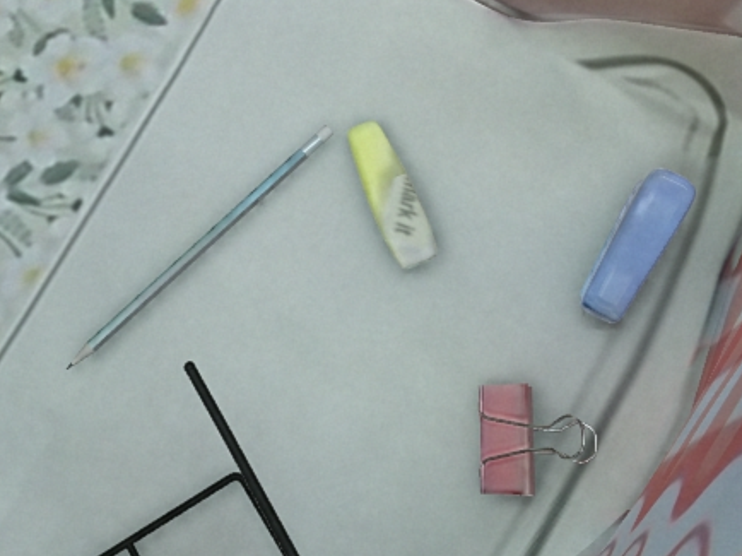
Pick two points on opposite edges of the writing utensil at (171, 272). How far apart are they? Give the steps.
Actual span: about 19.1 cm
Opposite edges: (66, 369), (329, 129)
Span in the image = sqrt((329 - 66)^2 + (369 - 129)^2) = 356 px
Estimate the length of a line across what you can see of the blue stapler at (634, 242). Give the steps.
Actual span: about 8.3 cm
Opposite edges: (592, 314), (676, 173)
Span in the image = sqrt((676 - 592)^2 + (314 - 173)^2) = 164 px
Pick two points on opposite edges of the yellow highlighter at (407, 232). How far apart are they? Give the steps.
Actual span: about 4.8 cm
Opposite edges: (385, 181), (420, 263)
Span in the image = sqrt((420 - 385)^2 + (263 - 181)^2) = 89 px
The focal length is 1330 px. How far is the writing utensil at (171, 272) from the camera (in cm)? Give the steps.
Distance from the camera = focal length * actual span / span in the image = 1330 * 19.1 / 356 = 71.4 cm
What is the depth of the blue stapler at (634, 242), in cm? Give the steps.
Distance from the camera = focal length * actual span / span in the image = 1330 * 8.3 / 164 = 67.3 cm
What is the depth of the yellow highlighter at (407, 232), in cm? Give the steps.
Distance from the camera = focal length * actual span / span in the image = 1330 * 4.8 / 89 = 71.7 cm
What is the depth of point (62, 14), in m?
0.76
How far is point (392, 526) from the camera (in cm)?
67.6
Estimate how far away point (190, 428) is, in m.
0.70
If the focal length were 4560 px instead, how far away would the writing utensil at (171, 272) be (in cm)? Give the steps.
Distance from the camera = focal length * actual span / span in the image = 4560 * 19.1 / 356 = 244.7 cm
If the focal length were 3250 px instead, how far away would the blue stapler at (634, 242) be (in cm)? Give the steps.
Distance from the camera = focal length * actual span / span in the image = 3250 * 8.3 / 164 = 164.5 cm
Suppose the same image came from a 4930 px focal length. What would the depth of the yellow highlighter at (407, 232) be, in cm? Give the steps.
Distance from the camera = focal length * actual span / span in the image = 4930 * 4.8 / 89 = 265.9 cm
